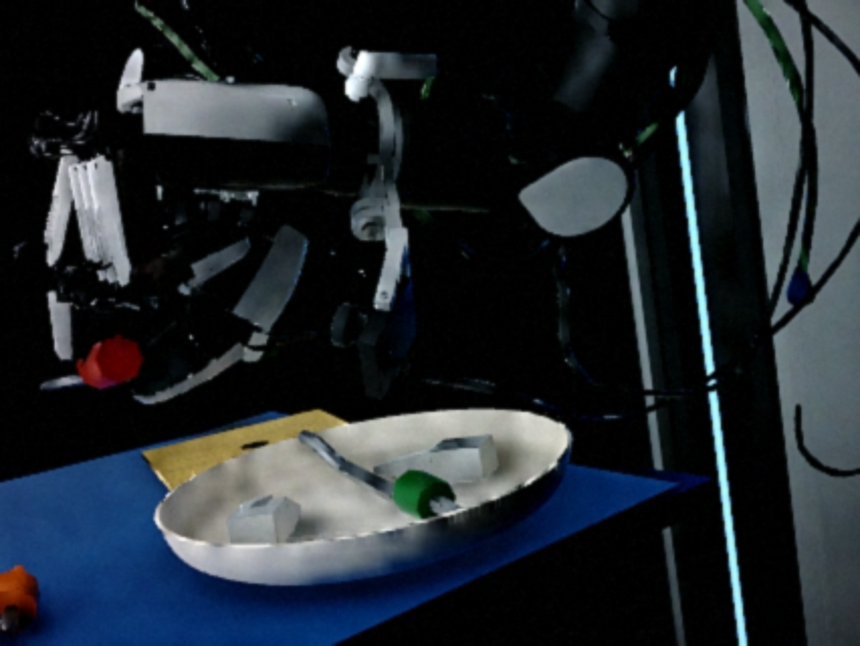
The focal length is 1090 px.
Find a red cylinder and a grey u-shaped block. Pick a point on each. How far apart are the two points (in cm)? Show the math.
Red cylinder: at (120, 356), depth ≈ 48.6 cm
Grey u-shaped block: at (441, 463), depth ≈ 55.4 cm
Difference across the image ≈ 14.9 cm
Depth difference = 55.4 - 48.6 = 6.8 cm
Total distance = sqrt(difference across the image^2 + depth difference^2) = sqrt(14.9^2 + 6.8^2) = 16.4 cm
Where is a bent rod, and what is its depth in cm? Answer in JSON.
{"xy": [412, 487], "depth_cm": 47.6}
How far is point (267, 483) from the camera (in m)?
0.584
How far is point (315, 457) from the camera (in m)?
0.605
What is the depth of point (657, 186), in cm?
91.6
